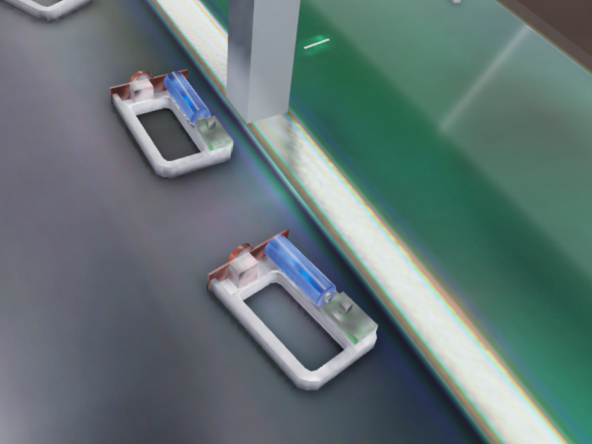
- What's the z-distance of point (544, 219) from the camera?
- 51.9 centimeters
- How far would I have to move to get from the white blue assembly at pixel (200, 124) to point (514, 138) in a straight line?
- 26.5 centimeters
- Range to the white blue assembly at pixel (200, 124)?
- 53.4 centimeters
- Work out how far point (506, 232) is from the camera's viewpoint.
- 50.6 centimeters
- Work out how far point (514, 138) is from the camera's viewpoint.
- 58.1 centimeters
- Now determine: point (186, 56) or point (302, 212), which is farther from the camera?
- point (186, 56)
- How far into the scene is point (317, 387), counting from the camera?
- 40.5 centimeters
